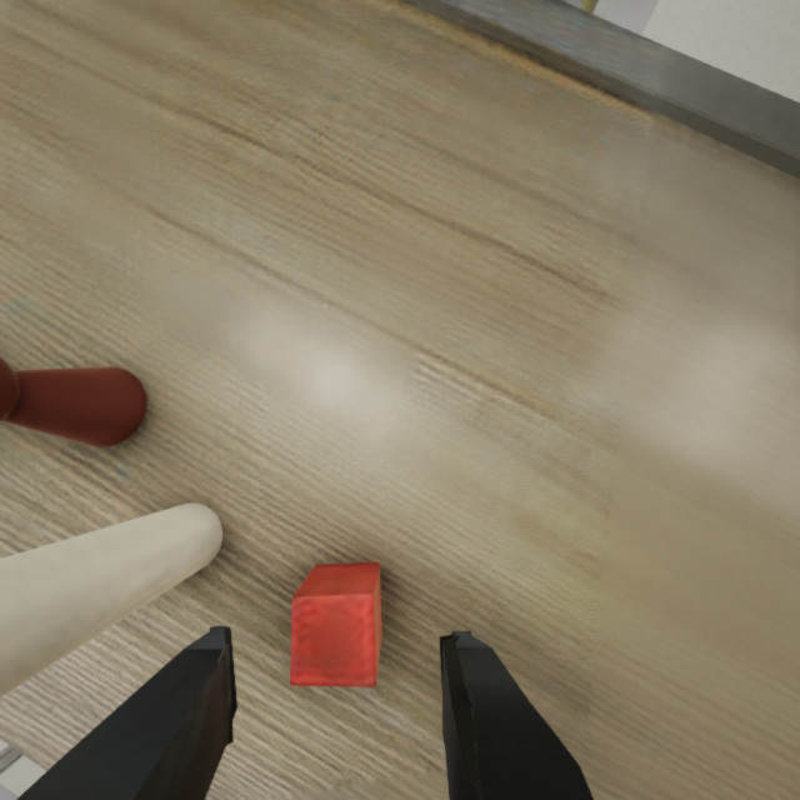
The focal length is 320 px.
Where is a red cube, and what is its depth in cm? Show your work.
Position in the image: (336, 600)
Edges: (291, 623), (380, 625)
Span in the image = sqrt((380 - 291)**2 + (625 - 623)**2) = 89 px
True span ~ 3.4 cm
Distance from the camera = focal length * true span / span in the image = 320 * 3.4 / 89 = 12.2 cm
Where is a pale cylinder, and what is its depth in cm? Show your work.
Position in the image: (103, 579)
Edges: (65, 540), (118, 622)
Span in the image = sqrt((118 - 65)**2 + (622 - 540)**2) = 98 px
True span ~ 2.8 cm
Distance from the camera = focal length * true span / span in the image = 320 * 2.8 / 98 = 9.1 cm
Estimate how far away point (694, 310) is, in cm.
15.3
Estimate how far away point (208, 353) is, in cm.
15.3
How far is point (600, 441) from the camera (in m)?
0.146
